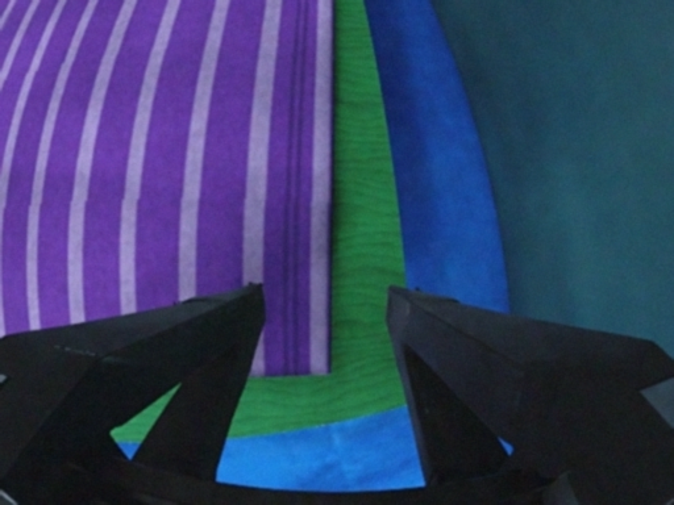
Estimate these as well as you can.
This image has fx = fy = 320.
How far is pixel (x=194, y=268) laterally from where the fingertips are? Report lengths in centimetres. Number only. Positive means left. 5
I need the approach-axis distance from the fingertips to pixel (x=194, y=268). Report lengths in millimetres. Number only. 13
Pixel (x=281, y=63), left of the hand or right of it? left
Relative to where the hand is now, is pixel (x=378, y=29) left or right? right
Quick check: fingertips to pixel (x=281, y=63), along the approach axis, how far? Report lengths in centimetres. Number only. 6
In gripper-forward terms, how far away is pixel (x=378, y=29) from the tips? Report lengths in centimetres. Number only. 20
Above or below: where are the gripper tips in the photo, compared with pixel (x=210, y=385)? above
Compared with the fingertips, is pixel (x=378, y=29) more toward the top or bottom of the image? top
